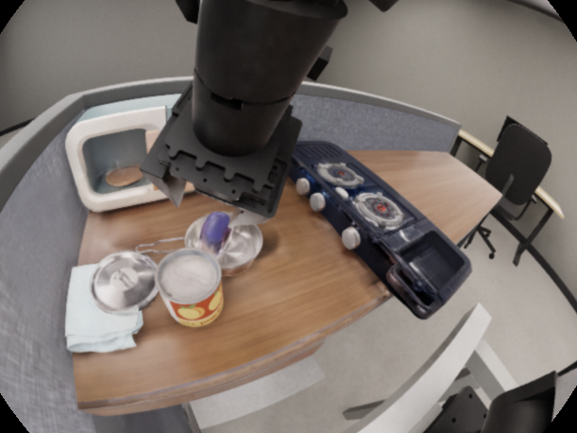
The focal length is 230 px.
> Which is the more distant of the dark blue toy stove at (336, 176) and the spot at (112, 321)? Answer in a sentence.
The more distant is the dark blue toy stove at (336, 176).
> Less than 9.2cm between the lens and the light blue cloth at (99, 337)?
No
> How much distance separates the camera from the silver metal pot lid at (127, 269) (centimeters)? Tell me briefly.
Roughly 22.3cm from the viewpoint.
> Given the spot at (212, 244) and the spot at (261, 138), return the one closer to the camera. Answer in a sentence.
That's the spot at (261, 138).
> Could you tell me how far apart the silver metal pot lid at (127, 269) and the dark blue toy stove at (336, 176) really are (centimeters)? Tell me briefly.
approx 35.7cm
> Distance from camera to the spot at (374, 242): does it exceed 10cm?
Yes
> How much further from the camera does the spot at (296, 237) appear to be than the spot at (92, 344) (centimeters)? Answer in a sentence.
The spot at (296, 237) is farther by 18.6cm.
